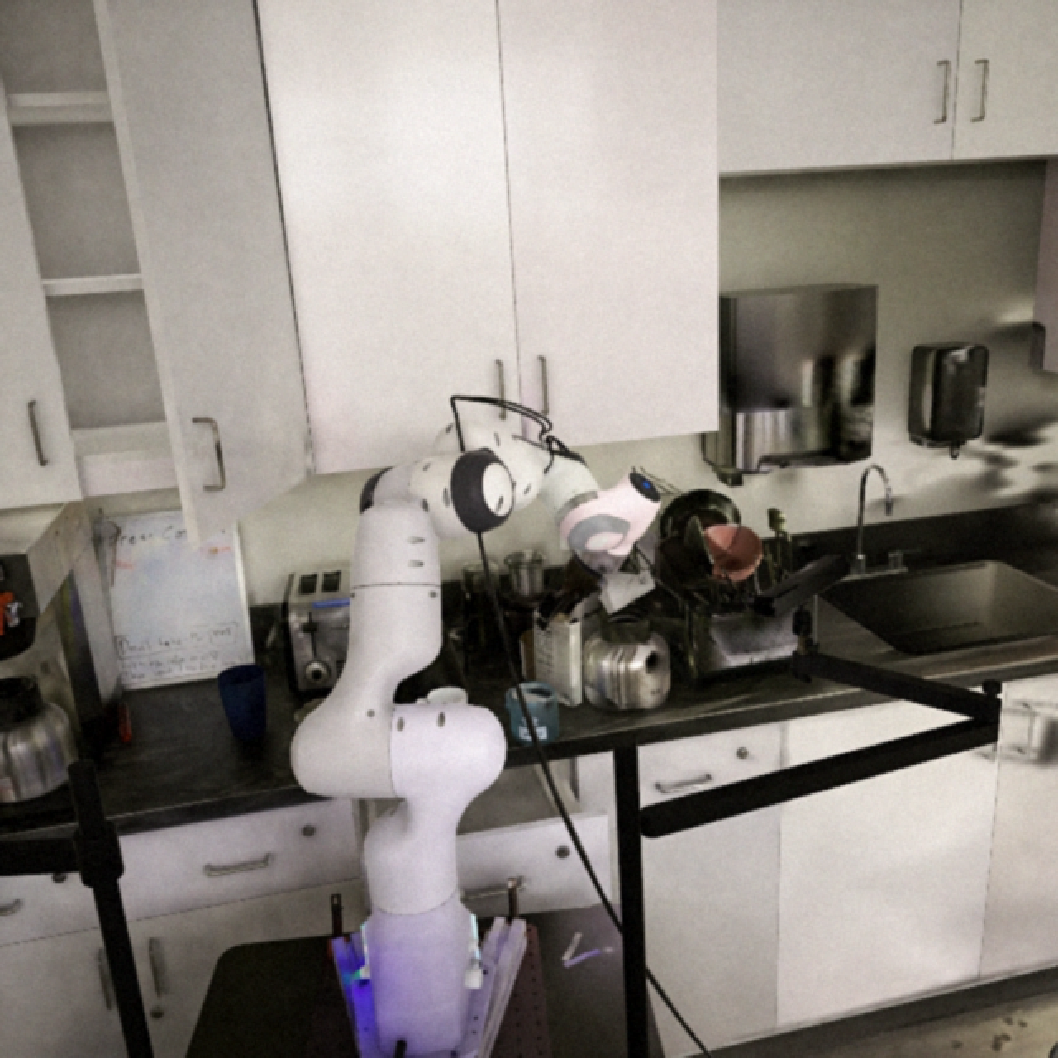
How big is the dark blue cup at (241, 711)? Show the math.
Real span ≈ 13.8 cm
Opposite edges: (241, 664), (241, 740)
Apparent span = 740 - 664 = 76 px
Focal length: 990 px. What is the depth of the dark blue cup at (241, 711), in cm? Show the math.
Distance = focal length · real span / apparent span = 990 · 13.8 / 76 = 179.8 cm
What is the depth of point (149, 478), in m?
1.766
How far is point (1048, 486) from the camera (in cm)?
257.3
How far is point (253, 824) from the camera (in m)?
1.668
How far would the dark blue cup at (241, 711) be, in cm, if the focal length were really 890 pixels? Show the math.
Distance = focal length · real span / apparent span = 890 · 13.8 / 76 = 161.6 cm
